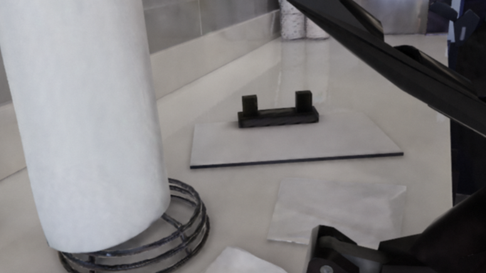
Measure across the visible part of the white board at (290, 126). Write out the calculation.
True size: about 30.3 cm
Edges: (193, 133), (373, 121)
Size in pixels = sqrt((373 - 193)^2 + (133 - 121)^2) = 180 px
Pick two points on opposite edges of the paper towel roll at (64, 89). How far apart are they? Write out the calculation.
True size: about 12.2 cm
Edges: (12, 97), (152, 76)
Size in pixels = sqrt((152 - 12)^2 + (97 - 76)^2) = 142 px
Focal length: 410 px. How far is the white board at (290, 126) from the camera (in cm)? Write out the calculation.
Distance = focal length * true size / size in pixels = 410 * 30.3 / 180 = 69.0 cm
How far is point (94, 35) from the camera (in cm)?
32.3
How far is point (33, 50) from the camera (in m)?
0.318
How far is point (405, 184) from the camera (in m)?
0.508
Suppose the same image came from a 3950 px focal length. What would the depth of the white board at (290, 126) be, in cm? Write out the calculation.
Distance = focal length * true size / size in pixels = 3950 * 30.3 / 180 = 664.9 cm
